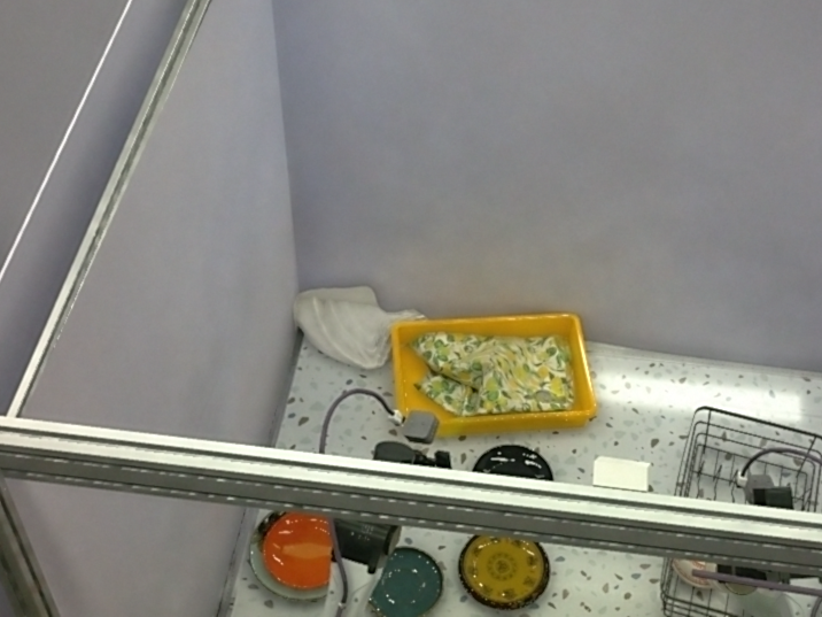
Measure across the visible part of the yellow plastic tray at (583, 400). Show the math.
True size ≈ 37.4 cm
Edge pixels: (395, 380), (589, 370)
Apparent size = √((589 − 395)² + (380 − 370)²) = 194 px
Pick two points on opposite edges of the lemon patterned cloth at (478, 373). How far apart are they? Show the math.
True size ≈ 28.9 cm
Edge pixels: (424, 376), (571, 368)
Apparent size = √((571 − 424)² + (376 − 368)²) = 147 px
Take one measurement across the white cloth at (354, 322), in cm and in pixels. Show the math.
True size ≈ 15.2 cm
Edge pixels: (337, 359), (371, 289)
Apparent size = √((371 − 337)² + (359 − 289)²) = 78 px
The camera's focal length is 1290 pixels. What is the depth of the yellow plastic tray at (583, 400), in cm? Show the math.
Depth = focal length × true size / apparent size = 1290 × 37.4 / 194 = 248.7 cm
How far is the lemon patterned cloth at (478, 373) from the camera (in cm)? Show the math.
Depth = focal length × true size / apparent size = 1290 × 28.9 / 147 = 253.6 cm
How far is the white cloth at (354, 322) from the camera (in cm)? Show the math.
Depth = focal length × true size / apparent size = 1290 × 15.2 / 78 = 251.4 cm
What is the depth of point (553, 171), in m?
2.29
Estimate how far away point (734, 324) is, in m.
2.53
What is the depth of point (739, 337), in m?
2.56
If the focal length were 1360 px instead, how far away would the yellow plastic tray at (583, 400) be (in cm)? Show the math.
Depth = focal length × true size / apparent size = 1360 × 37.4 / 194 = 262.2 cm
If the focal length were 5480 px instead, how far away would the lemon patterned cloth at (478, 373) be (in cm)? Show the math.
Depth = focal length × true size / apparent size = 5480 × 28.9 / 147 = 1077.4 cm
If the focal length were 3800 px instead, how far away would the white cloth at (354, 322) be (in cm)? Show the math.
Depth = focal length × true size / apparent size = 3800 × 15.2 / 78 = 740.5 cm
